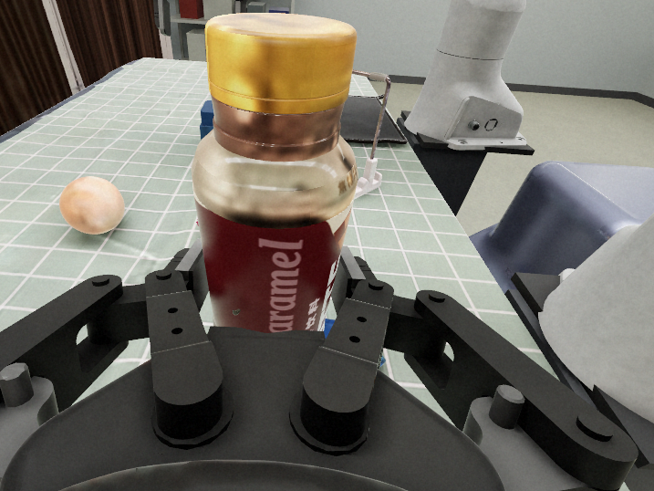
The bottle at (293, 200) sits 8.7 cm from the camera.
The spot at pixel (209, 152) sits 9.0 cm from the camera.
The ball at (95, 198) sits 29.8 cm from the camera.
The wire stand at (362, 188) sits 46.1 cm from the camera.
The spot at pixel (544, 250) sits 55.2 cm from the camera.
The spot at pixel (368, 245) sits 39.0 cm from the camera.
